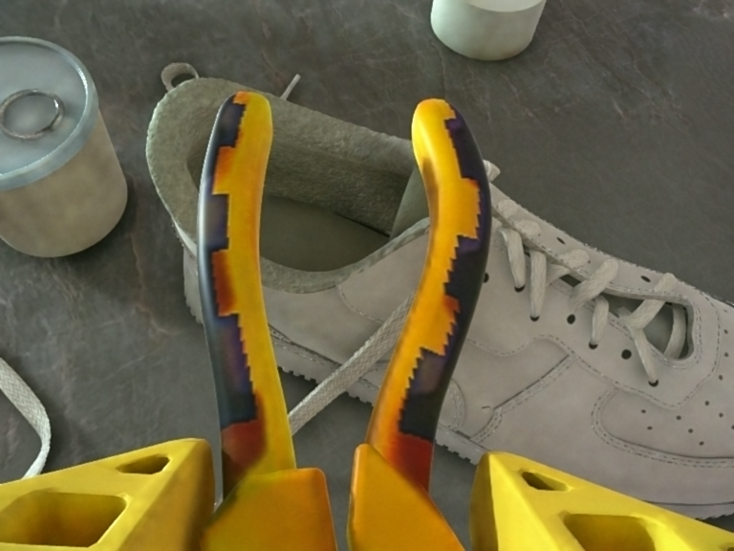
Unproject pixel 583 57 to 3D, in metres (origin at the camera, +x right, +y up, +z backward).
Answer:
(0.135, 0.136, -0.381)

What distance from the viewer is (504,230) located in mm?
197

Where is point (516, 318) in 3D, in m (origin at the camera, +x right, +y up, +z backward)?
(0.051, -0.015, -0.208)

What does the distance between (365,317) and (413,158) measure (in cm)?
5.6

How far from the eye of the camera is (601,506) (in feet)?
0.24

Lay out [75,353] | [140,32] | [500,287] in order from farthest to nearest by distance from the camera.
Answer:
[140,32] > [75,353] > [500,287]

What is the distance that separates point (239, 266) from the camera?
0.10 metres

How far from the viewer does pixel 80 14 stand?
1.239 ft

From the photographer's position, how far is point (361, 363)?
21.3cm

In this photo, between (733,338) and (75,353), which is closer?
(733,338)

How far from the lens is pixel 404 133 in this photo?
0.35 meters

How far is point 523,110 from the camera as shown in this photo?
35.9 cm

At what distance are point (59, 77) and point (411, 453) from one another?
0.23 m

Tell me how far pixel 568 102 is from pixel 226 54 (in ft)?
0.68

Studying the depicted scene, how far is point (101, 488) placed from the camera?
71mm

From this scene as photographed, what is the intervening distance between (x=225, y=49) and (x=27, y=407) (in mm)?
229

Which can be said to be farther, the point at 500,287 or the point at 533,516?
the point at 500,287
